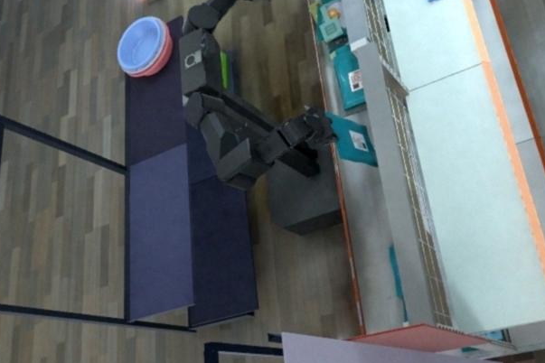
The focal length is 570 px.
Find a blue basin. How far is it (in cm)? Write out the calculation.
Location: (157, 26)
Opposite edges: (126, 69), (152, 18)
Apparent size = sqrt((152 - 126)^2 + (69 - 18)^2) = 57 px
True size ≈ 34.6 cm
Depth = focal length * true size / apparent size = 570 * 34.6 / 57 = 346.0 cm
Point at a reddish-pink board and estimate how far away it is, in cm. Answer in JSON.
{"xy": [418, 334], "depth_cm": 134.2}
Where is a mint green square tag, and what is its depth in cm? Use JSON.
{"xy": [327, 29], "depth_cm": 234.6}
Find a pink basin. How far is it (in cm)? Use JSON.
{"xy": [156, 65], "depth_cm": 340.0}
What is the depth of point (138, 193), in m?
3.251
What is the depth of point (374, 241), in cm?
204.0
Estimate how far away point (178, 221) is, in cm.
303.2
